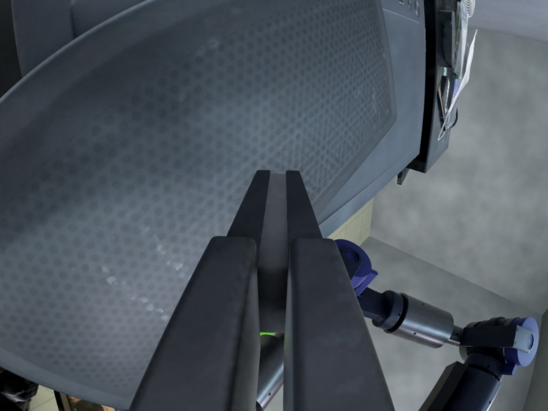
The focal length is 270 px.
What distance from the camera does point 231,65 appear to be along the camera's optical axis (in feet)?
0.316

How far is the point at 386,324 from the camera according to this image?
0.383 metres

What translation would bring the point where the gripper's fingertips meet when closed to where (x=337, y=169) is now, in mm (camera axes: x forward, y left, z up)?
(87, -42, 22)

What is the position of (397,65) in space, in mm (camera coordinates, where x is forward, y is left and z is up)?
(201, -113, 127)

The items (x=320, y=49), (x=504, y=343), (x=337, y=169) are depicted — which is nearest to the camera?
(x=320, y=49)

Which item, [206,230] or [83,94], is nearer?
[83,94]

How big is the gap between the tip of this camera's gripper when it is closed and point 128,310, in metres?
0.081

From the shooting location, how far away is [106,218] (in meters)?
0.082

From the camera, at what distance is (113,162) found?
0.256ft

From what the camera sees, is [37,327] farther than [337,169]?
No

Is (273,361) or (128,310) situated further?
(273,361)

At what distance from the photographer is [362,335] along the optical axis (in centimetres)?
2.3

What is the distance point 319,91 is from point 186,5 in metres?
0.086

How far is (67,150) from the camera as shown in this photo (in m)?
0.065

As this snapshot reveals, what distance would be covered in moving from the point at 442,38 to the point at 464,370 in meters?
0.560

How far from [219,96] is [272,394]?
33.7cm

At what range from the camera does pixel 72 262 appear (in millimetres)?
76

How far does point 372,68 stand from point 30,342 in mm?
254

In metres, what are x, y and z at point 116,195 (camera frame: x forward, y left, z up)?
(0.083, 0.055, 0.004)

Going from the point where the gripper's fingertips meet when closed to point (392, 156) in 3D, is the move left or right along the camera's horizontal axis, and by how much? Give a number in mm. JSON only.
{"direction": "right", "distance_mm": 117}

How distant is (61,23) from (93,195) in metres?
0.059

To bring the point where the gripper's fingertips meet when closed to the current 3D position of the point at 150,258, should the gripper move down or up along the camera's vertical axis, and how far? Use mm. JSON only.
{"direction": "down", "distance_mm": 24}

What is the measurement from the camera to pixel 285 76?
0.118m

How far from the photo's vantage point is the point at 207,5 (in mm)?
79

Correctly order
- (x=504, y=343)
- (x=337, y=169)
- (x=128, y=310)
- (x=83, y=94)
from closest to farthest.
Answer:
(x=83, y=94) → (x=128, y=310) → (x=337, y=169) → (x=504, y=343)

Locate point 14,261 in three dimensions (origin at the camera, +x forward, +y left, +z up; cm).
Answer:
(5.9, 8.8, -1.9)

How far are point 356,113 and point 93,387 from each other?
23.1 centimetres
